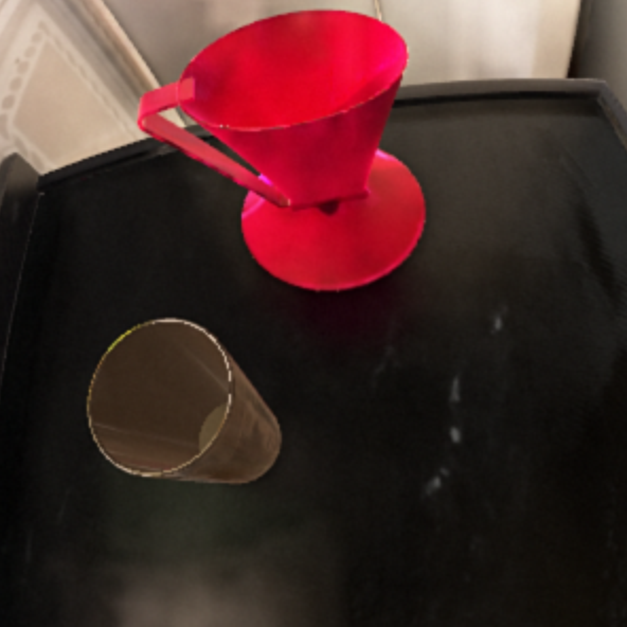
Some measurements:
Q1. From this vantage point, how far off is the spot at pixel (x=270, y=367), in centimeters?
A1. 29.0

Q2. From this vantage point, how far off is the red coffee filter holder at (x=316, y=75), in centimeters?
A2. 26.1

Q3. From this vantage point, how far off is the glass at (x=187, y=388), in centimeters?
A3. 24.2

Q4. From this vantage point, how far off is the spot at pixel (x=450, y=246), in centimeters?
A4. 30.4

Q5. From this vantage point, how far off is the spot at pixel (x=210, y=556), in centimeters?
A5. 24.6

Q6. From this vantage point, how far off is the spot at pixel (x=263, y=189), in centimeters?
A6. 30.0

